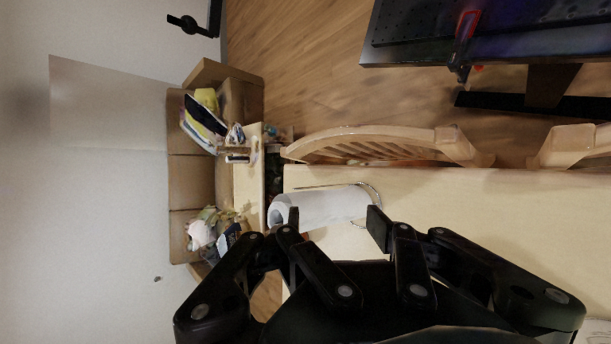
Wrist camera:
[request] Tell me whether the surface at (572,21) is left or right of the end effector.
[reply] Right.
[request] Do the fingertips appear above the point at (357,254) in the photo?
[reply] Yes.
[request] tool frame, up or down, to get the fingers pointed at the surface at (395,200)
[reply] The gripper should go down.
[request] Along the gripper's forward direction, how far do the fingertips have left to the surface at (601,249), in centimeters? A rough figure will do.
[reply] 7 centimeters or so.
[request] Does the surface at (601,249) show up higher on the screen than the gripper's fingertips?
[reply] No.
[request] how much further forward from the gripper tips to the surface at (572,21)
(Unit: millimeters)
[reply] About 135 millimeters, forward only.
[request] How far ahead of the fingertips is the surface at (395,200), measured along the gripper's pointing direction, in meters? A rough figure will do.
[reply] 0.29 meters in the pointing direction.
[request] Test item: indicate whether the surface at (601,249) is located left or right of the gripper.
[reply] Confirmed: right.
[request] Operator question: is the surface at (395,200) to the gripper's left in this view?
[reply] No
